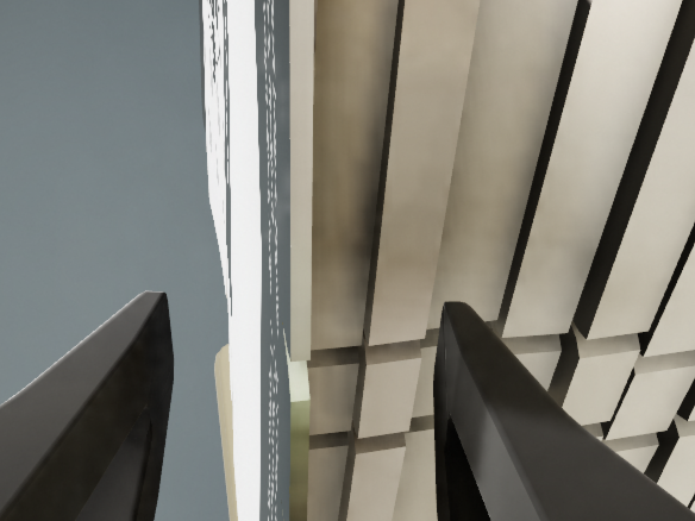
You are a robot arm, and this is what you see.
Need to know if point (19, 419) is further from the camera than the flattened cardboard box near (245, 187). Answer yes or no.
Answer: no
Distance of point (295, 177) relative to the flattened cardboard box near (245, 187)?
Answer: 98 mm
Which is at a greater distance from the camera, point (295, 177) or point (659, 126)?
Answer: point (659, 126)
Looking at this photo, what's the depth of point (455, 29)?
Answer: 120 mm
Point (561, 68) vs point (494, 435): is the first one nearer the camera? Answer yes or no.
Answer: no
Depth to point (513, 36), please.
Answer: 125 mm
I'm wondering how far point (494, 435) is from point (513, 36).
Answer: 64 mm
